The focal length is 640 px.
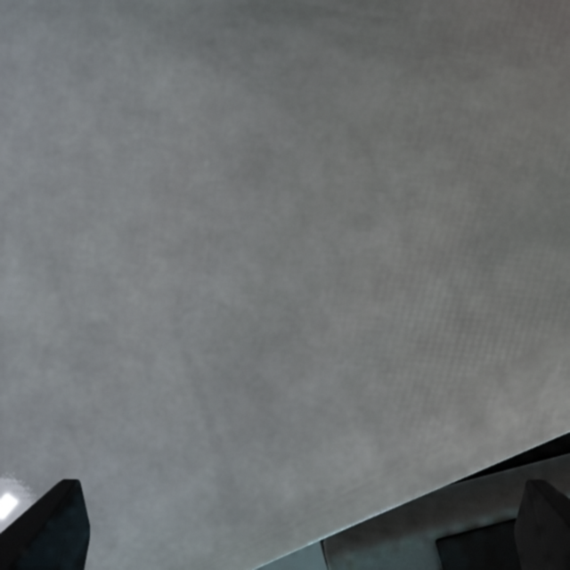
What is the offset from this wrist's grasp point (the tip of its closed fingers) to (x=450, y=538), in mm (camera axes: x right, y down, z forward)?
(200, 273, 675)

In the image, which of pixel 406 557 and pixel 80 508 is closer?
pixel 80 508

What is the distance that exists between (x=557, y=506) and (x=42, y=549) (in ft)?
0.256

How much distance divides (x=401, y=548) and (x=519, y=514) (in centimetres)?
74.6

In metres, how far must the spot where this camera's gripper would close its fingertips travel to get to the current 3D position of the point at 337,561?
0.760

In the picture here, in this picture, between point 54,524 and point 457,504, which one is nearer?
point 54,524

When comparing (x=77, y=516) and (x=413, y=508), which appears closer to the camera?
(x=77, y=516)

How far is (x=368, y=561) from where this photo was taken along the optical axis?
2.611 feet

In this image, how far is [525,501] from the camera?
111 mm

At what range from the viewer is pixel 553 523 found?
0.326ft

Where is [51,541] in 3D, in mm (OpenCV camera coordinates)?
(-35, 39, 97)

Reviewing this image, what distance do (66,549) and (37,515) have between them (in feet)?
0.036

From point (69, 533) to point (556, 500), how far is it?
0.258 feet

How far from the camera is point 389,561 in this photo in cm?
79.6

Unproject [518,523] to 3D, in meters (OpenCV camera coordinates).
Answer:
(0.042, 0.042, 0.114)

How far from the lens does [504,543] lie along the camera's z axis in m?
0.788

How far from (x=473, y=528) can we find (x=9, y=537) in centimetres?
80.0

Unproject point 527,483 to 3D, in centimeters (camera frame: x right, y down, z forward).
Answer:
(4.2, 3.4, 11.0)

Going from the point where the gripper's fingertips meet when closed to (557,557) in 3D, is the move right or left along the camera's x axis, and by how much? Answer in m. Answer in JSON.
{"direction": "right", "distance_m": 0.038}

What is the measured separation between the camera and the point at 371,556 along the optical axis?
0.796 metres

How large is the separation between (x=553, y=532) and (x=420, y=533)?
0.759m

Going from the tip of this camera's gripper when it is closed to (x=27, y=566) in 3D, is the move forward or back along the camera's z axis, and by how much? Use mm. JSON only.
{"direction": "back", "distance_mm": 25}

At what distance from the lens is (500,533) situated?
0.787 metres

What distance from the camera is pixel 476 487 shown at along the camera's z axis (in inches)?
32.42

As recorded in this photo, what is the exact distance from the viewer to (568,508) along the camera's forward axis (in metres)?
0.099
